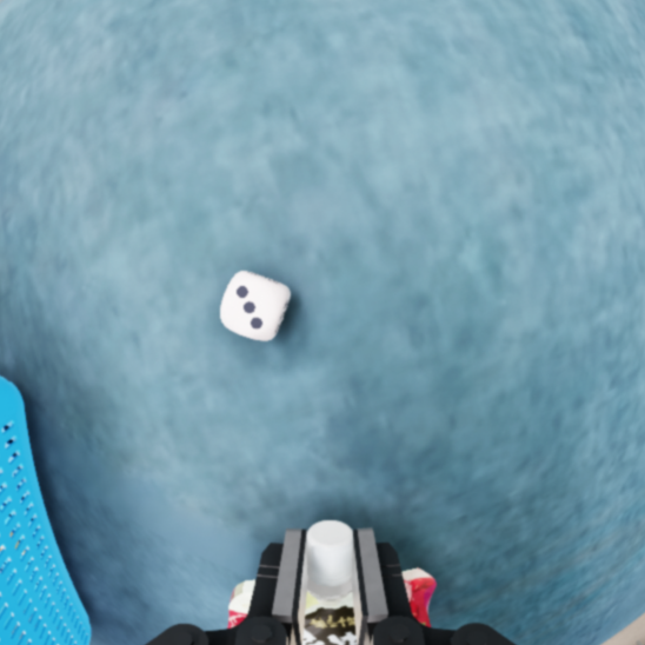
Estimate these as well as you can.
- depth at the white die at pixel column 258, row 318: 10 cm
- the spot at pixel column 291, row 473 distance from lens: 12 cm
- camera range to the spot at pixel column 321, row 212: 11 cm
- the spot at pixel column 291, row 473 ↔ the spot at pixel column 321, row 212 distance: 10 cm
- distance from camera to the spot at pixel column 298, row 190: 11 cm
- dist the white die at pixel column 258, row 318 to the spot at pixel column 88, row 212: 9 cm
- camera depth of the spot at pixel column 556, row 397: 12 cm
